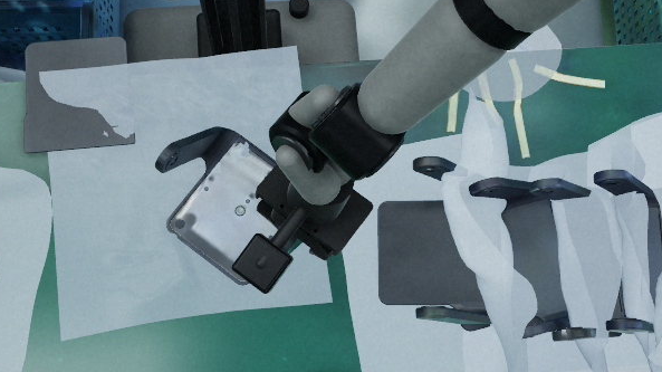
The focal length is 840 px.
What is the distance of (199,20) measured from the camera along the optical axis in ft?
5.20

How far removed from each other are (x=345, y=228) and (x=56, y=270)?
397 mm

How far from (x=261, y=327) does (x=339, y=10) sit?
0.88 metres

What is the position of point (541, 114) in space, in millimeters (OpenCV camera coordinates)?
(271, -92, 1080)

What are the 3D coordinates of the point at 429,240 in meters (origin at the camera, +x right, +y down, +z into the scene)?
(0.119, 0.066, 1.017)

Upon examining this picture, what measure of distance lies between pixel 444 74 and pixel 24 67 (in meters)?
1.16

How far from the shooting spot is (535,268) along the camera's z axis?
1009mm

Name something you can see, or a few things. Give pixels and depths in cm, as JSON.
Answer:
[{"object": "dark grey plate", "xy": [60, 122], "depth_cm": 103.7}]

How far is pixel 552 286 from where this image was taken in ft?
3.29

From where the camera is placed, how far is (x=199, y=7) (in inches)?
66.47

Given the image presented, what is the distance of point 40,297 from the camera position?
99.3 cm

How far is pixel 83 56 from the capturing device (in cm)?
105.8

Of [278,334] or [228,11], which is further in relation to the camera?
[228,11]

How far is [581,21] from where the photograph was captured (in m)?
1.93

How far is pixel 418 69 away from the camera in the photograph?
0.60 m

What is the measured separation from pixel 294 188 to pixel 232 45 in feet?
2.45

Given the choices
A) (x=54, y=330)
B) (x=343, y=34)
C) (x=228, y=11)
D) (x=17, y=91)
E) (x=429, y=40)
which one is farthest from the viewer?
(x=343, y=34)

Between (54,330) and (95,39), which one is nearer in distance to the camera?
(54,330)
